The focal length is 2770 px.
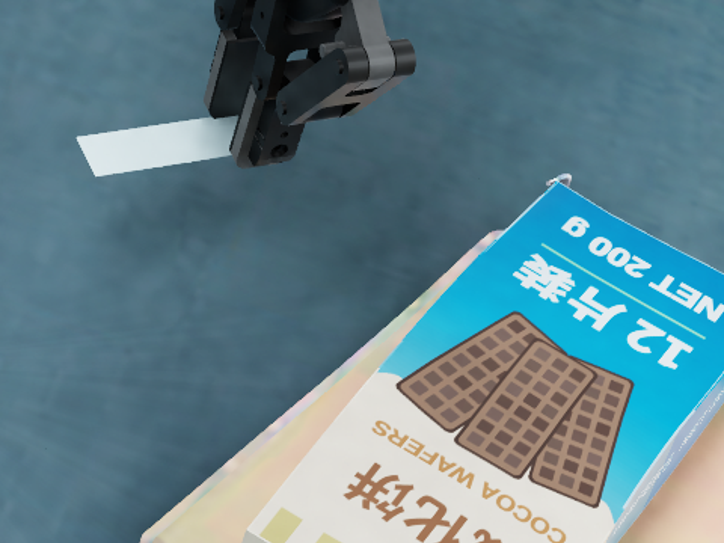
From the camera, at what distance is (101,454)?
37.12 inches

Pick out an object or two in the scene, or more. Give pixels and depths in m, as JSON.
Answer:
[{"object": "white strip", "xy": [107, 153], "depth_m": 0.954}]

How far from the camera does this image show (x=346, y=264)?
3.373 feet

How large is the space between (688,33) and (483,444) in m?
0.310

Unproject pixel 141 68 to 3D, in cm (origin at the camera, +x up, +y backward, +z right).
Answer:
(7.8, -107.3, -8.5)

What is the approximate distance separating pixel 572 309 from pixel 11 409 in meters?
0.196

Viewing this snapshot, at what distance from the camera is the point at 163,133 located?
3.171 feet

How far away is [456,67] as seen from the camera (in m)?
1.116

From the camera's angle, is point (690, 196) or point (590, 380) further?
point (690, 196)

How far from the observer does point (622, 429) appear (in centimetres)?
93.2

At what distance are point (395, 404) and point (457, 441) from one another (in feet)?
0.079

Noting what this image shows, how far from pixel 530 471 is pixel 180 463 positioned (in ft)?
0.403

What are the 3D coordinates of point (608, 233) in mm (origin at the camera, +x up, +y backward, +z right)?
(14, -994, 88)

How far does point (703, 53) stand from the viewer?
115.7 centimetres

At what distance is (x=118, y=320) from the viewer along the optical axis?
3.230 ft

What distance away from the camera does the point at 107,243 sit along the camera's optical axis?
100.8cm
